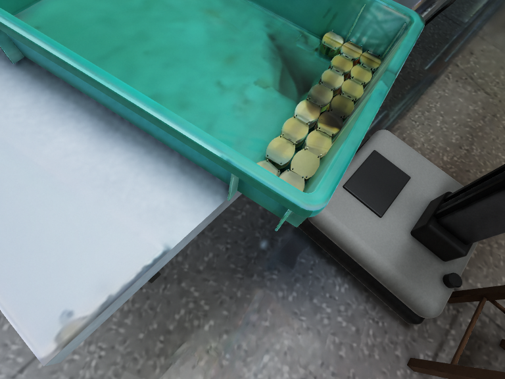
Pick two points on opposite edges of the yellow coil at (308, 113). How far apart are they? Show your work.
Actual size ~ 2.6 cm
Edges: (296, 106), (317, 118)
Size in pixels = sqrt((317 - 296)**2 + (118 - 106)**2) = 24 px
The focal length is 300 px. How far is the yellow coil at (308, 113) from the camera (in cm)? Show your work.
Distance from the camera = focal length * actual size / size in pixels = 300 * 2.6 / 24 = 32.5 cm
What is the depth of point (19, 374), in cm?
79.1
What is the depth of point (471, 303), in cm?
103.3
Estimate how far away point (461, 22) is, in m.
1.732
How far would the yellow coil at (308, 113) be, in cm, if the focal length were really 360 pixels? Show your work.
Distance from the camera = focal length * actual size / size in pixels = 360 * 2.6 / 24 = 39.0 cm
